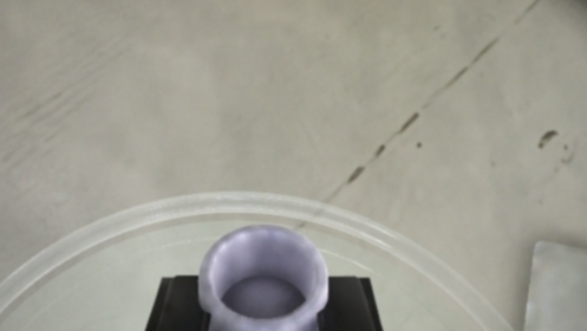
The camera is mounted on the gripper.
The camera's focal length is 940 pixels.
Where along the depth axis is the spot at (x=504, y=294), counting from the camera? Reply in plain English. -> It's 9.6 inches away.
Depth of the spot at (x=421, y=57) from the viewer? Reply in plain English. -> 10.5 inches, roughly.
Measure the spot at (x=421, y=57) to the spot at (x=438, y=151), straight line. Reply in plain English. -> 1.1 inches
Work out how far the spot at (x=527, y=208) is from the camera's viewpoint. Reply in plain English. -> 9.9 inches from the camera.
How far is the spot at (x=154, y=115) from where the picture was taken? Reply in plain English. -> The depth is 10.2 inches.
